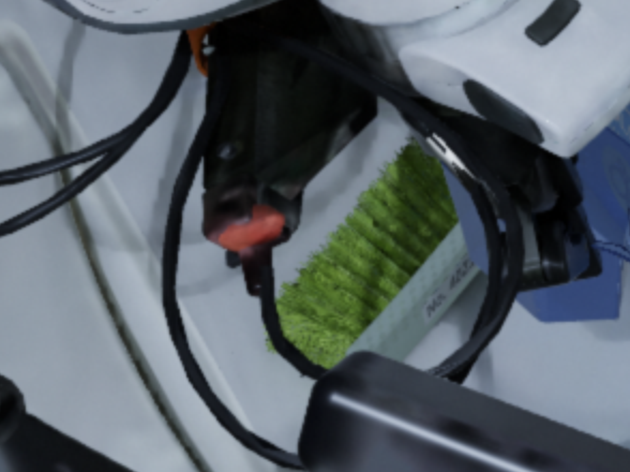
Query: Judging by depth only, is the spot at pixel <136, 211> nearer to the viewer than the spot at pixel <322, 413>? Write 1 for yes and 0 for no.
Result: 0
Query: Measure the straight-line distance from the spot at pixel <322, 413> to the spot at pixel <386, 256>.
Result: approx. 58.5 centimeters
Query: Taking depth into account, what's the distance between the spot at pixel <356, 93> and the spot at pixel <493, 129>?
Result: approx. 5.2 centimeters
